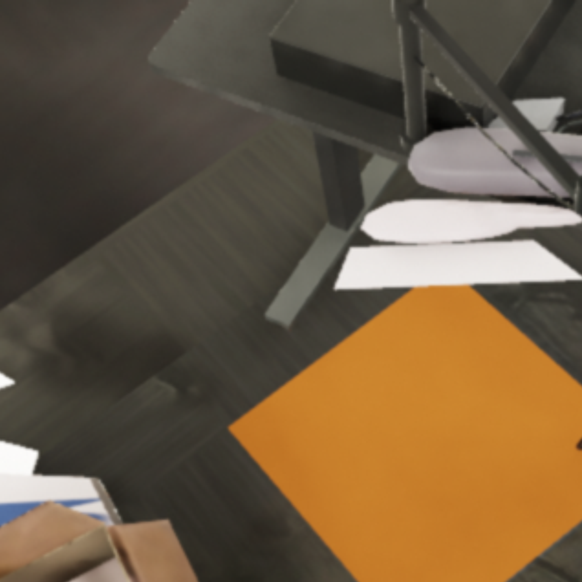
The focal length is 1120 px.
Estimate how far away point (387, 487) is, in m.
2.28
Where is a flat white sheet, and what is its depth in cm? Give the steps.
Location: (363, 266)
Opposite edges: (342, 268), (559, 259)
Size in the image = sqrt((559 - 342)^2 + (268 - 259)^2) = 217 px
True size: about 29.4 cm
Distance from the camera = focal length * true size / size in the image = 1120 * 29.4 / 217 = 151.7 cm
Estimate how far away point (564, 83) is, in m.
1.68
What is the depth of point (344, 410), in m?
2.38
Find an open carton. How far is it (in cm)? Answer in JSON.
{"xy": [81, 535], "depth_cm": 202.3}
